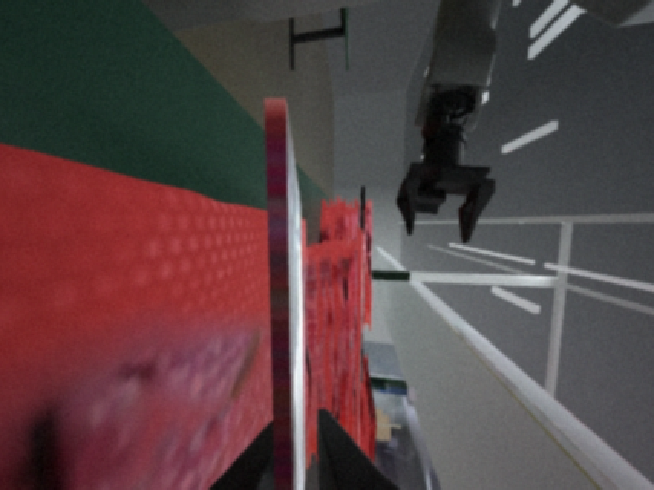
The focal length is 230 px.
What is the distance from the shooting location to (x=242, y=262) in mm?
96

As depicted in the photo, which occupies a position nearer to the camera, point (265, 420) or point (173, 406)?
point (173, 406)

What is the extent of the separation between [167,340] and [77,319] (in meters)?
0.02

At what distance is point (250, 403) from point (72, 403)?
87mm

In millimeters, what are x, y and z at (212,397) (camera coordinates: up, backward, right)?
(-53, -75, -40)

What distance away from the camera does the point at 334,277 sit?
27.4 cm

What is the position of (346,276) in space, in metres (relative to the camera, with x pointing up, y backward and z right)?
(-0.038, -0.271, 0.020)

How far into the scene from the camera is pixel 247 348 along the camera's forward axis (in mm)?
101

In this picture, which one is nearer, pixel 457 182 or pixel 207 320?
pixel 207 320

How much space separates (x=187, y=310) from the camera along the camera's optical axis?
62 mm

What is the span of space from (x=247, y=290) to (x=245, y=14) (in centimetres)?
32.1

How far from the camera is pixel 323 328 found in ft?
0.89

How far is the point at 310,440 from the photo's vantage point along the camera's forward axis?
30.3 centimetres

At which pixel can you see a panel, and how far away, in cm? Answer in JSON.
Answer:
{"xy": [288, 354], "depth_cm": 4.1}

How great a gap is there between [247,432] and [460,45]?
566 millimetres

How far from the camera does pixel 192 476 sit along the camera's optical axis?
2.56 inches

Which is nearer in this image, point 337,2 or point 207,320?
point 207,320

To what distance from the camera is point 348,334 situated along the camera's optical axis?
276 millimetres
